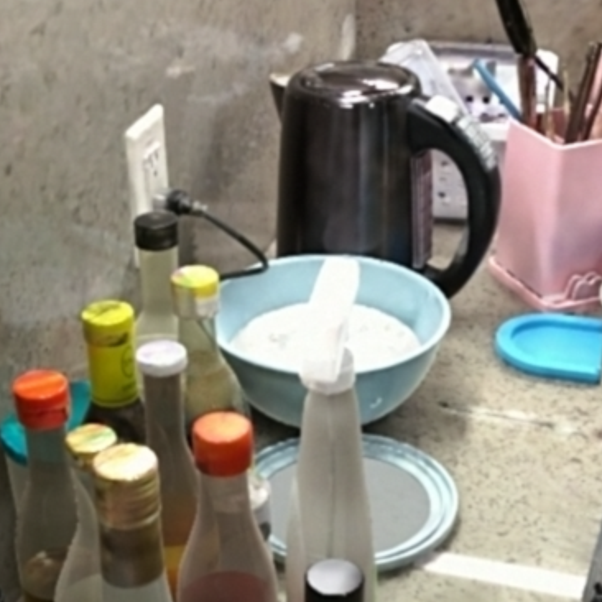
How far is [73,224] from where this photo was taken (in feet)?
3.08

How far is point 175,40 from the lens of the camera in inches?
43.24

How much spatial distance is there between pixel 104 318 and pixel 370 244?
498 mm

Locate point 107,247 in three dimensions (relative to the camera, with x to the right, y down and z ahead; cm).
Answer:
(-15.1, -4.1, 100.7)

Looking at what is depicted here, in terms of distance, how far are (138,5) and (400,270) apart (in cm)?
33.7

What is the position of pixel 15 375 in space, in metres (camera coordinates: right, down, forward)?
(-0.195, 0.051, 0.876)

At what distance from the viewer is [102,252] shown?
99.8 centimetres

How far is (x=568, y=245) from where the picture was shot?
4.257 ft

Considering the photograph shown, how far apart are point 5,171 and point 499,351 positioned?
0.56 metres

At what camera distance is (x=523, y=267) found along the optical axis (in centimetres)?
133.6

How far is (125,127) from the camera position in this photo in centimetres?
101.6

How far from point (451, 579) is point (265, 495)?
0.21 meters

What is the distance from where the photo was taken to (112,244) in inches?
39.98

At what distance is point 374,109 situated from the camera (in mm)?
1157
